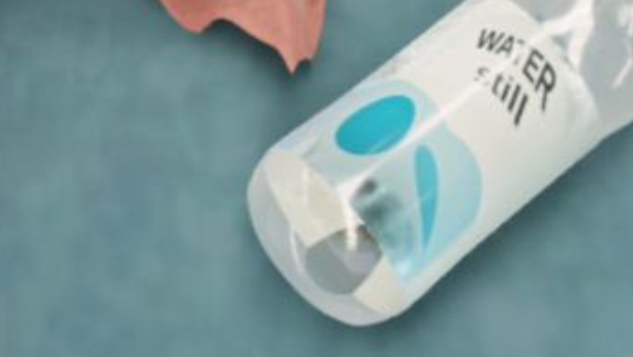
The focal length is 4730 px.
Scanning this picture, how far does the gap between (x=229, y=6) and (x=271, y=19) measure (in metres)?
0.01

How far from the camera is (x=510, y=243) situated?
4.286 ft

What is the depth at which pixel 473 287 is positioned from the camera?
130.0 cm

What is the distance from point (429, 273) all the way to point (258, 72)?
93mm

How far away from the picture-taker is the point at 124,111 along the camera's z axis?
4.324 feet

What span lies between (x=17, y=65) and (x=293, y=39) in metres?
0.08

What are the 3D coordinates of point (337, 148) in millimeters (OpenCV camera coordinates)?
(6, -8, 1257)

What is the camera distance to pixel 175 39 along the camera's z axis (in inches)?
52.28

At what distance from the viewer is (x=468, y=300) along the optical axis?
4.260 ft

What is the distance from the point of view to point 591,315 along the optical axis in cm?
129.8

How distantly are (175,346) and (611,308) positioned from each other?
12.0 cm

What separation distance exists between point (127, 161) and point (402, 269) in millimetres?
97

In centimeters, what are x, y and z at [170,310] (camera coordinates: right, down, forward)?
(-4.0, 3.6, 129.3)

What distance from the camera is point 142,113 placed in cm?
131.8

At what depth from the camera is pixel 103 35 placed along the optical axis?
132.7cm

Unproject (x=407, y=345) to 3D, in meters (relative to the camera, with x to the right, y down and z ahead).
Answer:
(0.025, 0.046, 1.292)

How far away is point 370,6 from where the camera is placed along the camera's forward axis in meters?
1.33
